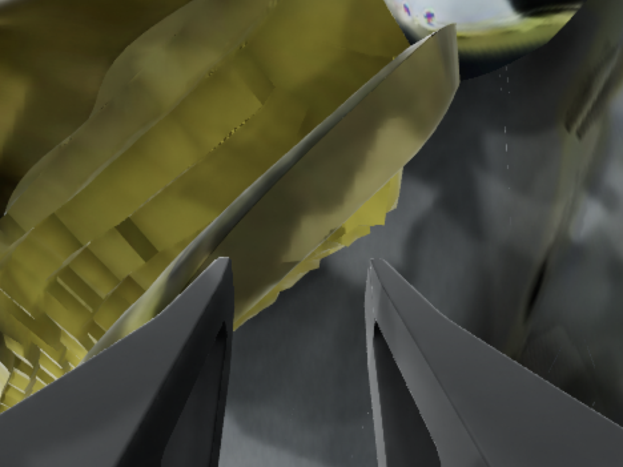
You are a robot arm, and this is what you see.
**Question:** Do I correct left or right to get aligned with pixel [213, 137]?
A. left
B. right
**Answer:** A. left

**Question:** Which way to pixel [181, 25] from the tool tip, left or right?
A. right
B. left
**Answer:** B. left

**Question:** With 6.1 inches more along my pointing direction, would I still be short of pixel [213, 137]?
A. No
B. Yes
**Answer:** A. No

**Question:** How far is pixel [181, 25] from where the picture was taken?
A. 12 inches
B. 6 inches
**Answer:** B. 6 inches

